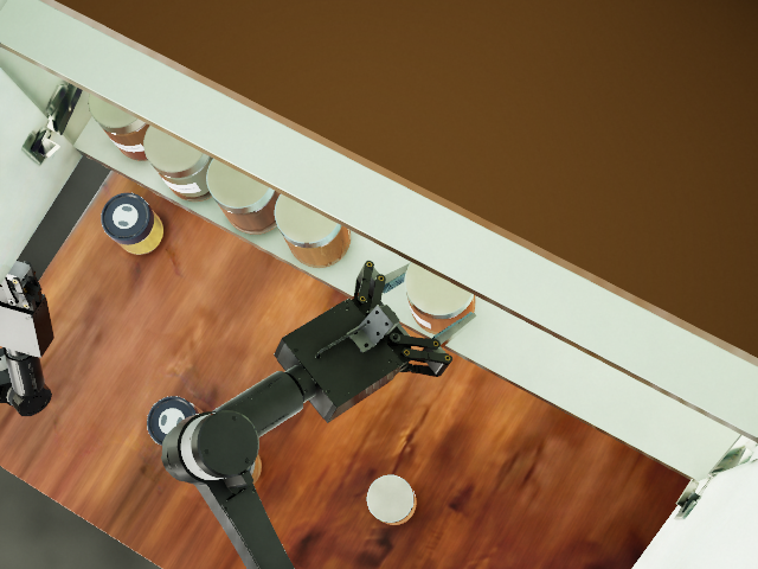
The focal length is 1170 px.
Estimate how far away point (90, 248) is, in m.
2.18
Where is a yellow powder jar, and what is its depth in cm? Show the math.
Pixel: (142, 247)
Opposite edges: (130, 252), (162, 222)
Size in the image = sqrt((162 - 130)^2 + (252 - 222)^2) = 44 px
True size ≈ 8.0 cm
Depth = focal length * true size / size in the image = 1170 * 8.0 / 44 = 212.7 cm
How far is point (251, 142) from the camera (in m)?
1.14
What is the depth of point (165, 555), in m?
2.03
